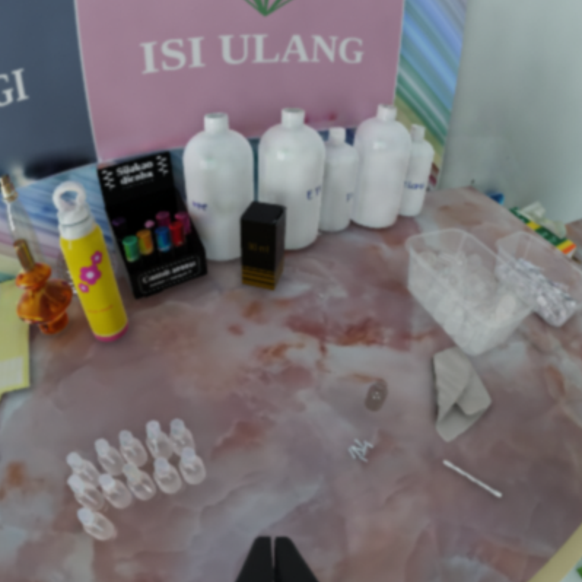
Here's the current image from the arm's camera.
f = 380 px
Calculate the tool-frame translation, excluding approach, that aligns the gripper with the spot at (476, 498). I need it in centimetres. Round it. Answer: 20 cm to the right, 17 cm down
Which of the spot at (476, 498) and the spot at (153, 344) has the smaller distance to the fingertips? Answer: The spot at (476, 498)
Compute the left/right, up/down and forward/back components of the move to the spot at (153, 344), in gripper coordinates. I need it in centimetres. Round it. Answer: 13 cm to the left, 6 cm down, 36 cm forward
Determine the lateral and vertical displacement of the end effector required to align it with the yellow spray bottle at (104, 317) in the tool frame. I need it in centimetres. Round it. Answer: 18 cm to the left, 2 cm down
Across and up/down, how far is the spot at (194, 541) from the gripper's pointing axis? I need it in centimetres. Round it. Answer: 6 cm to the left, 18 cm down
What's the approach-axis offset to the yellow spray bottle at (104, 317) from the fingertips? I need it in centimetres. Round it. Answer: Approx. 34 cm
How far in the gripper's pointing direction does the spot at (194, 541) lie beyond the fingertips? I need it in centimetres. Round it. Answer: Approx. 17 cm
